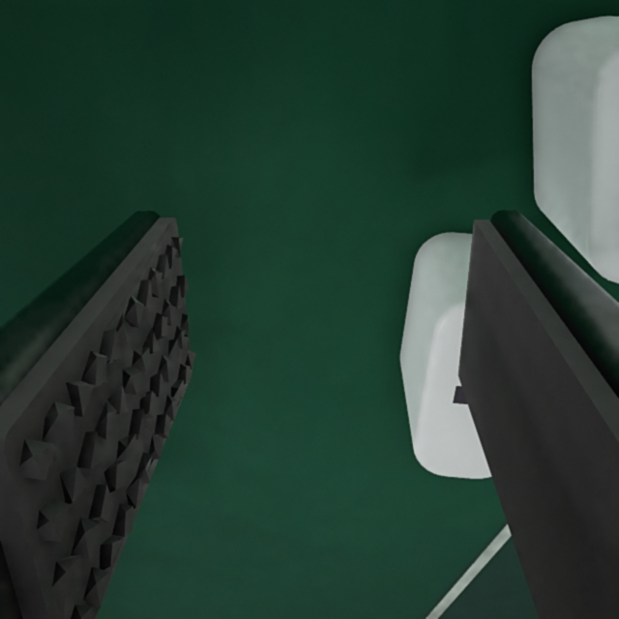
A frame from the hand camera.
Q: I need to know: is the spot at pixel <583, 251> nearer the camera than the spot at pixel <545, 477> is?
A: nope
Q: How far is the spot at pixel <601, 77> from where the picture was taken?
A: 10.8 centimeters
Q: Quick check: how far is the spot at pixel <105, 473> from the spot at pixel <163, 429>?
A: 1.7 centimeters
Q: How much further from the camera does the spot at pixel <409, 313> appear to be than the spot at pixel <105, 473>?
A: 11.0 centimeters
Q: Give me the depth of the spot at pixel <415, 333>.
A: 15.7 centimeters
